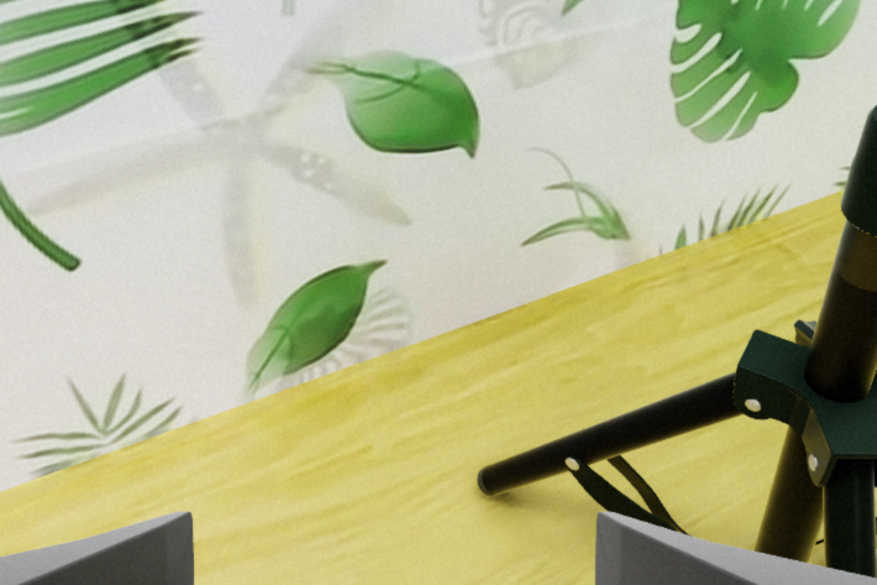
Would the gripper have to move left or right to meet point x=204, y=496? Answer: left
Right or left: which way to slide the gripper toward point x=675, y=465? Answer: Hmm, right.
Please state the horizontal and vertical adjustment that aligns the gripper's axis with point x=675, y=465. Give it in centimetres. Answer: Move 16.0 centimetres right and 14.3 centimetres down.
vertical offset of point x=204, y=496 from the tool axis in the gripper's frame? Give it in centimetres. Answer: For the arm to point straight at point x=204, y=496, its up/down shift in the end effector's frame is 16.5 centimetres down.
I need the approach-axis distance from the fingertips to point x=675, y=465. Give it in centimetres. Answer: Close to 33.6 centimetres.
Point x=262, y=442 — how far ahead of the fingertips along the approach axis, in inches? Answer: About 14.7 inches.
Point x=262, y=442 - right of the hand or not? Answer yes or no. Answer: No.
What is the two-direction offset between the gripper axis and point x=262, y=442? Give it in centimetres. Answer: It's 8.6 centimetres left and 14.5 centimetres down in the gripper's frame.
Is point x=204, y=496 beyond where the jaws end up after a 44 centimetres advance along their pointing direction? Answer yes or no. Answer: No.
